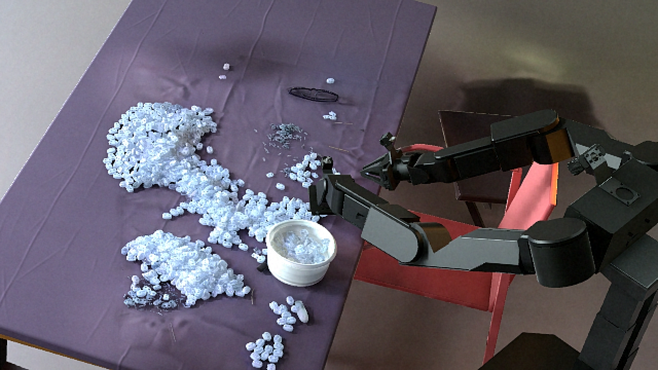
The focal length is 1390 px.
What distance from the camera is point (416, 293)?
11.910 feet

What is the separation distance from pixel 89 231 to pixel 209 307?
0.359 metres

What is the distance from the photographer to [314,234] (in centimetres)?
333.5

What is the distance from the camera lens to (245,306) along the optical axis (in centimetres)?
318.2

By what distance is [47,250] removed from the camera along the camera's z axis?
3.213 m

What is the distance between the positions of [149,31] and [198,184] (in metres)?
0.689

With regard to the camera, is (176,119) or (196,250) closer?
(196,250)

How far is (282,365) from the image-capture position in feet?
10.056

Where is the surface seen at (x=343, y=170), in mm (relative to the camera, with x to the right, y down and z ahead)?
(39, -39, 3615)

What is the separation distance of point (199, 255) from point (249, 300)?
0.541ft

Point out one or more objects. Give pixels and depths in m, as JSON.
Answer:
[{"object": "white plastic tub", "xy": [287, 271], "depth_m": 3.230}]

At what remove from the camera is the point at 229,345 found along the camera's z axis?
121.37 inches

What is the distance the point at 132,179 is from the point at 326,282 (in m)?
0.560

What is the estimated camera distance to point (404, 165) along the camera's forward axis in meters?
3.478

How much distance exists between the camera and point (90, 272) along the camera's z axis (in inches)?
125.24

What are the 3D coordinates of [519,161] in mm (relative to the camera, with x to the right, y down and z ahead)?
(464, -56, 3377)

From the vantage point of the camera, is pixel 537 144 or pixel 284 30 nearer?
pixel 537 144

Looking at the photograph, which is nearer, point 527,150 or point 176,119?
point 527,150
